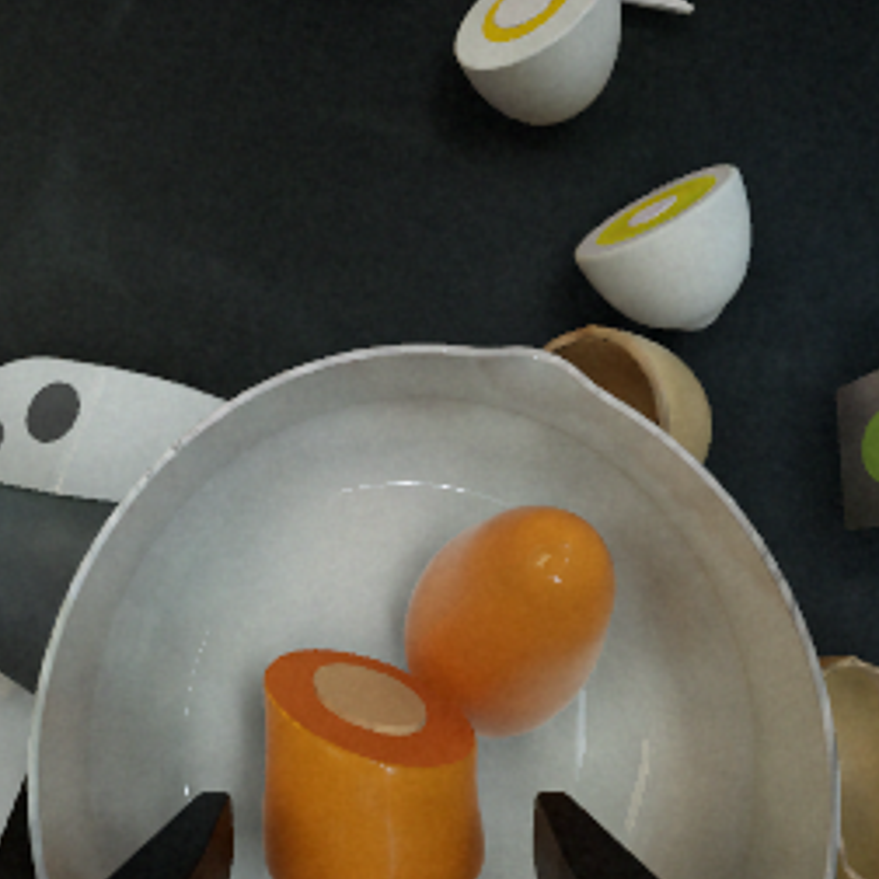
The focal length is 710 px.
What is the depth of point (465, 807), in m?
0.10
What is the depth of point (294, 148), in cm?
19.4
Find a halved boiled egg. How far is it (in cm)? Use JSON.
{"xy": [524, 33], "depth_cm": 16.6}
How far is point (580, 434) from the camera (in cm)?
12.1
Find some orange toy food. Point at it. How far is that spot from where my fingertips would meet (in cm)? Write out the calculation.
Where the fingertips would meet: pixel (383, 825), depth: about 9.8 cm
Orange toy food: pixel (381, 779), depth: about 9.6 cm
Ahead = object depth - fingertip depth = 9.6 - 9.8 = -0.2 cm
Right of the fingertips: about 0.0 cm
Down from the fingertips: about -0.8 cm
Distance = sqrt(ahead^2 + right^2 + down^2) = sqrt((-0.2)^2 + 0.0^2 + (-0.8)^2) = 0.8 cm
